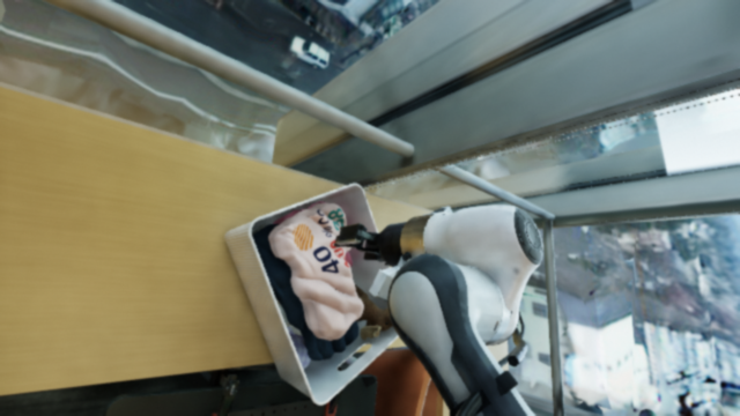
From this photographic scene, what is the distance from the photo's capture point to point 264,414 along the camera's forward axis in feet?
2.20

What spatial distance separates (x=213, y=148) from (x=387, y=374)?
93.3 centimetres

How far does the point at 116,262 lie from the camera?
563 millimetres

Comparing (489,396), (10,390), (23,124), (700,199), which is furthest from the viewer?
(700,199)

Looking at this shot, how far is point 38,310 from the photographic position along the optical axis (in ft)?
1.62

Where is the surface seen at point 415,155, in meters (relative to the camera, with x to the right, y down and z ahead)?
(0.121, -0.140, 0.855)

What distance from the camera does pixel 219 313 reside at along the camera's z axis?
0.66 meters

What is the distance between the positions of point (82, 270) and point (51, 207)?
11.3 cm

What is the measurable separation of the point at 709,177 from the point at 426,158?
1.12m

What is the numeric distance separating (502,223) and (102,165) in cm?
66.1

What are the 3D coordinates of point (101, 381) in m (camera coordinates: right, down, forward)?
(-0.443, 0.287, 0.530)

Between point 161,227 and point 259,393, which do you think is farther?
point 259,393

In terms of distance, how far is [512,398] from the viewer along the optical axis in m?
0.27

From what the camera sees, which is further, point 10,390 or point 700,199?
point 700,199

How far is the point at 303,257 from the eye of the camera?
63.4 centimetres

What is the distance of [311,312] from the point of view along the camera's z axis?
0.63 meters

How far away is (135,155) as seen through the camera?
1.973ft
